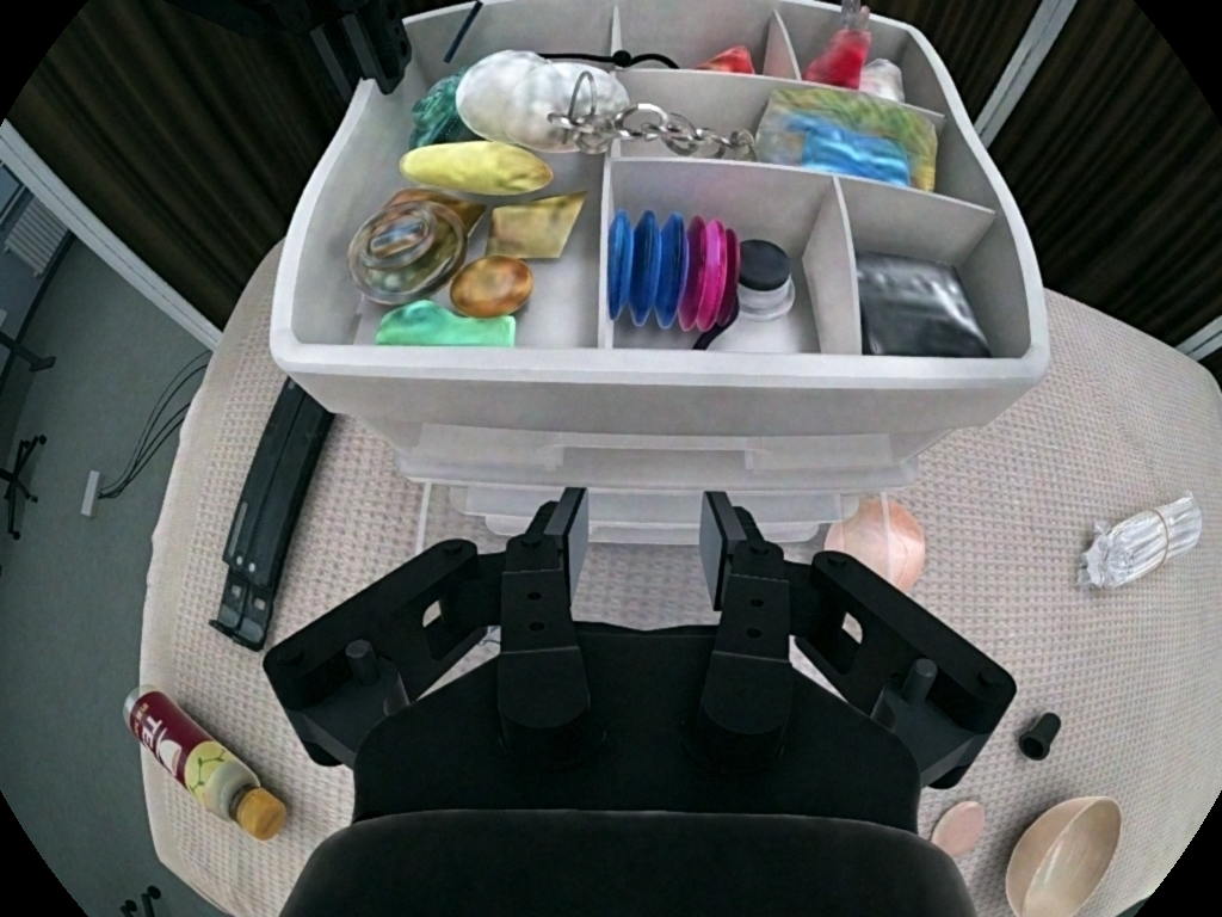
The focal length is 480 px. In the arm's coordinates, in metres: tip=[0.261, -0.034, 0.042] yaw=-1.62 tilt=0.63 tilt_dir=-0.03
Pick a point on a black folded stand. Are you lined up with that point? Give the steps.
Black folded stand: at (260, 574)
Spot straight below the gripper: (643, 553)
Offset right in the image ≈ -0.281 m
Offset up in the image ≈ -0.034 m
Image right, in the arm's axes = (cos(yaw), sin(yaw)) = (cos(-1.62), sin(-1.62)) = (-0.049, -0.999)
Image up, in the arm's axes = (-sin(yaw), cos(yaw)) = (0.999, -0.049)
Move = offset right * image right + offset up * image up = -0.281 * (-0.049, -0.999) + (-0.034) * (0.999, -0.049) = (-0.020, 0.282) m
New position = tip + move = (0.261, -0.034) + (-0.020, 0.282) = (0.241, 0.248) m
Length of the move = sqrt((-0.020)^2 + 0.282^2) = 0.283 m
Lined up (within 0.02 m)? 0.283 >= 0.02, so no
